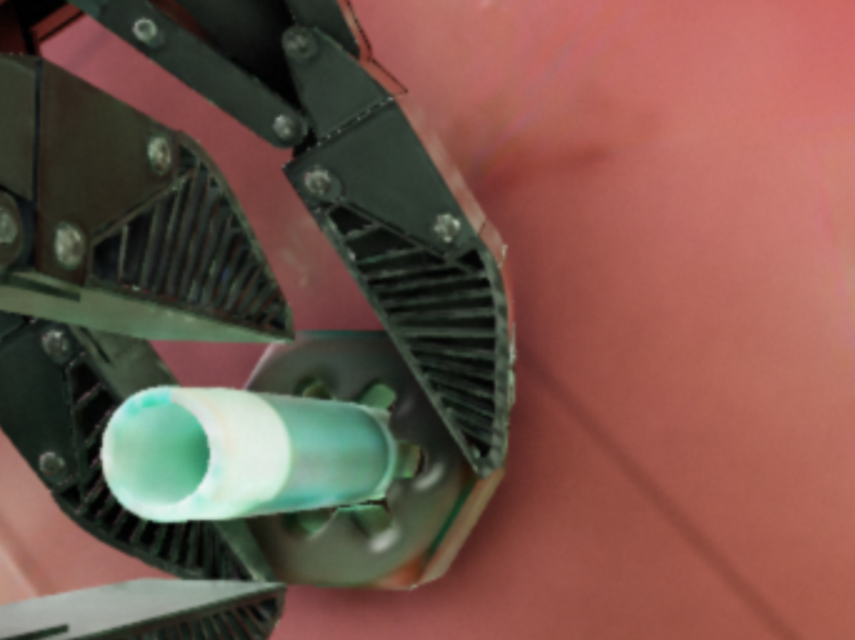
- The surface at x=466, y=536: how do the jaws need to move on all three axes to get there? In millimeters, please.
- right: 26mm, then down: 11mm, then forward: 61mm
